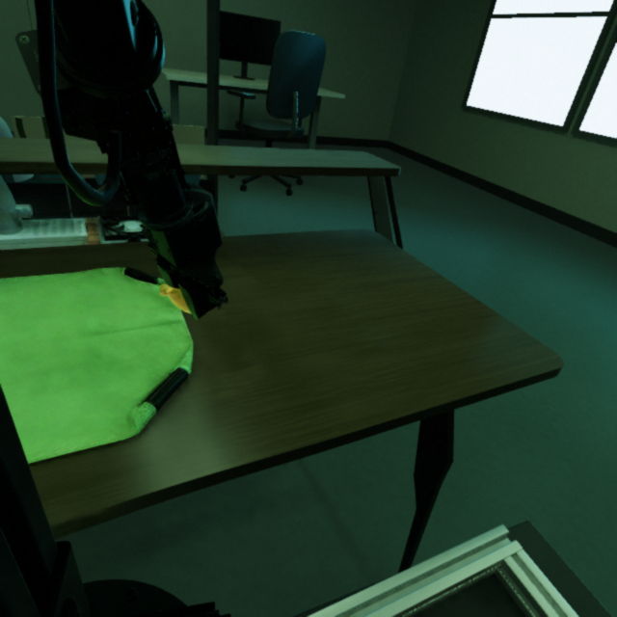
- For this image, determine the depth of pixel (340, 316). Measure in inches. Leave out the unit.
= 20.4
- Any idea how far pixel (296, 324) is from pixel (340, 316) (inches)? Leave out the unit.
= 2.4
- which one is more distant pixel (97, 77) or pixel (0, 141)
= pixel (0, 141)
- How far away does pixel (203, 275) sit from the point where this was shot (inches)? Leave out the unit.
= 12.9
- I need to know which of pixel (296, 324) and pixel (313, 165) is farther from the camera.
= pixel (313, 165)
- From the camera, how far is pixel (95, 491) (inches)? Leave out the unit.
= 11.2
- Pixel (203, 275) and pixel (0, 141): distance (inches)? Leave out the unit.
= 16.5
